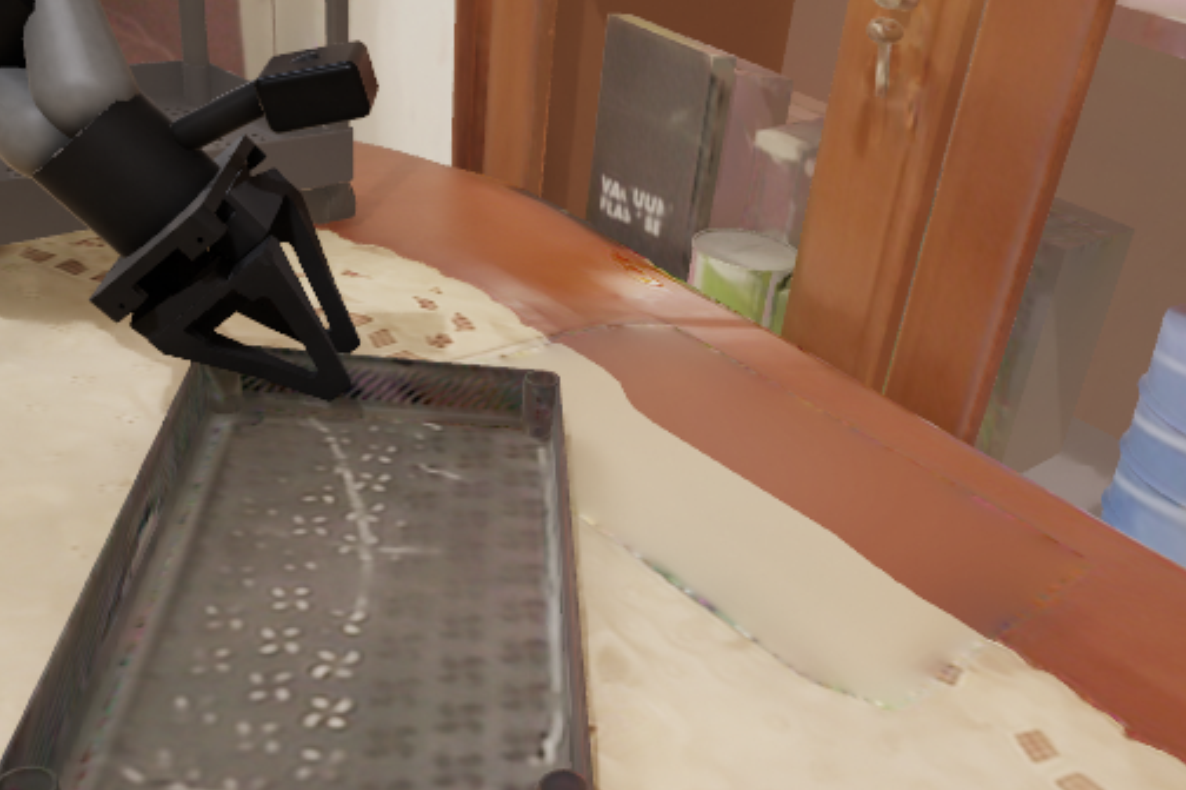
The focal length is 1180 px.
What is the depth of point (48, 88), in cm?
45.9
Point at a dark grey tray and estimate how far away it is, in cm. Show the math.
Location: (438, 734)
Opposite edges: (63, 626), (578, 613)
Span in pixels = sqrt((578 - 63)^2 + (626 - 613)^2) = 515 px
Actual span: about 17.6 cm
Distance from the camera = focal length * actual span / span in pixels = 1180 * 17.6 / 515 = 40.3 cm
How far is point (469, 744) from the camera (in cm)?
40.2
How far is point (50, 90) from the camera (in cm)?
45.9
